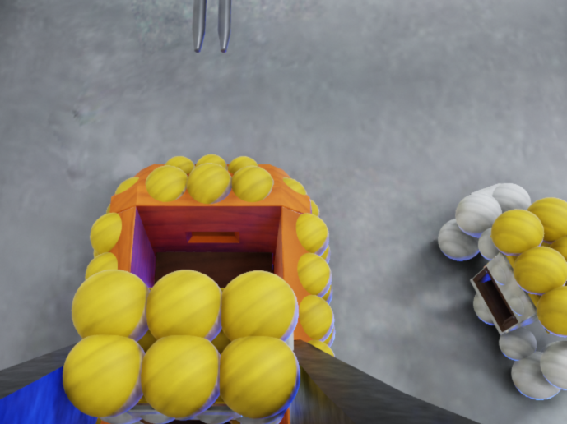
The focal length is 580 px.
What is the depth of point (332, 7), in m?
0.255
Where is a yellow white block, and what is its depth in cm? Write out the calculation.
Location: (216, 351)
Edges: (69, 352), (293, 352)
Span in pixels = 293 − 69 = 224 px
Physical span ≈ 3.6 cm
Depth = focal length × physical span ÷ span in pixels = 580 × 3.6 ÷ 224 = 9.3 cm
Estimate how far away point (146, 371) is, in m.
0.091
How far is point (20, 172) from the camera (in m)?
0.220
